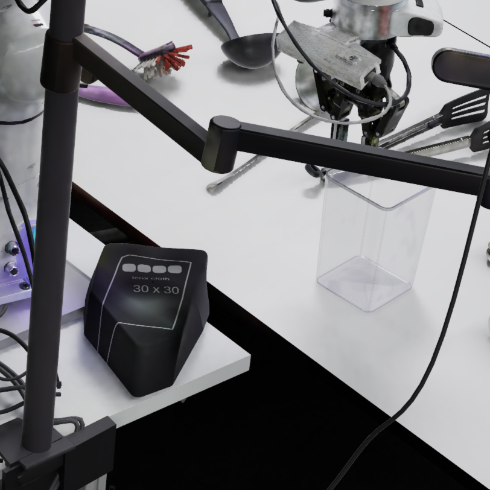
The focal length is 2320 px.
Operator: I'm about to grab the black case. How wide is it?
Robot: Best guess: 15 cm.
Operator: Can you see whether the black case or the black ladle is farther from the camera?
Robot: Probably the black ladle.
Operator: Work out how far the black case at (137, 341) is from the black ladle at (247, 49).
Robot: Straight line: 78 cm.
